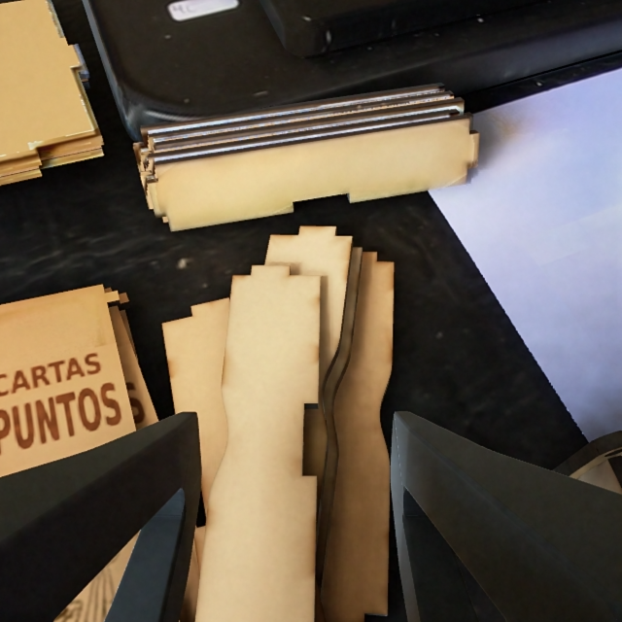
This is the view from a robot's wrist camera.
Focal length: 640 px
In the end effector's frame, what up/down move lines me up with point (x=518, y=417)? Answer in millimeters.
Down by 16 mm

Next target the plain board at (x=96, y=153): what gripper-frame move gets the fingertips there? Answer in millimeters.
Left by 56 mm, then up by 40 mm, then forward by 81 mm

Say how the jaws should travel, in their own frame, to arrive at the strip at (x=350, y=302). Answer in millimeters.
Right by 12 mm, then up by 8 mm, then forward by 51 mm

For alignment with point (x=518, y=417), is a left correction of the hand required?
No

